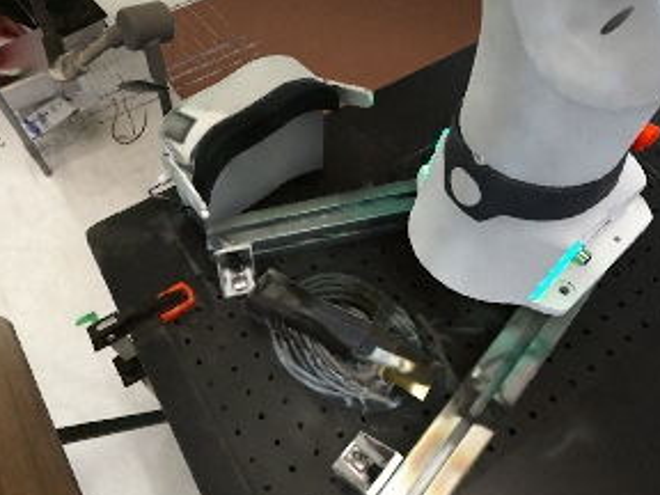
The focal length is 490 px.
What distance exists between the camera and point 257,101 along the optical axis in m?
0.472

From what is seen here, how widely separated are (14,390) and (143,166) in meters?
1.233

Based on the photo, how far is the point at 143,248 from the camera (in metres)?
0.555

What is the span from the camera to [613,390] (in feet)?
1.624

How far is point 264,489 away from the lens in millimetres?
430

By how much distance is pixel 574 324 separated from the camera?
0.515m

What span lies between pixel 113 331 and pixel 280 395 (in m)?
0.172

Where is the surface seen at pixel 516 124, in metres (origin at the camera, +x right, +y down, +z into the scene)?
(0.112, -0.076, 0.317)

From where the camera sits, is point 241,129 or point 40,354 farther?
point 40,354

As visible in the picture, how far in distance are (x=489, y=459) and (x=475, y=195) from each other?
22.7 centimetres

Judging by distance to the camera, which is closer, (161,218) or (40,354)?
(161,218)

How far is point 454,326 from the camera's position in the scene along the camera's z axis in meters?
0.508

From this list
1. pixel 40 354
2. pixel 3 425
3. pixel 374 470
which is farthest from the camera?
pixel 40 354

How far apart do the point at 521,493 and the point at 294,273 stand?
275 millimetres

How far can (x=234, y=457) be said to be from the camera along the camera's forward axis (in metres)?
0.435

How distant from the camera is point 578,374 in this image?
489 mm

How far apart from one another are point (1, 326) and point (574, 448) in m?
0.620

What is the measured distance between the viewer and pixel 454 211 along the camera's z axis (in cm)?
41.2

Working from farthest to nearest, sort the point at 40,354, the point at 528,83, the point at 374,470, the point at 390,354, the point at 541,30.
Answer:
the point at 40,354 → the point at 390,354 → the point at 374,470 → the point at 528,83 → the point at 541,30

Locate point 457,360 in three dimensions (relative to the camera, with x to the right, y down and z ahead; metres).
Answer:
(0.115, 0.105, 0.490)

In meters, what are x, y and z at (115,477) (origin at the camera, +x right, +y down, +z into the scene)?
(-0.502, 0.533, 1.126)

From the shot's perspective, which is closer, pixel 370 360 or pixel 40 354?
pixel 370 360

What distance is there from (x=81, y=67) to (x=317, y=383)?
395mm
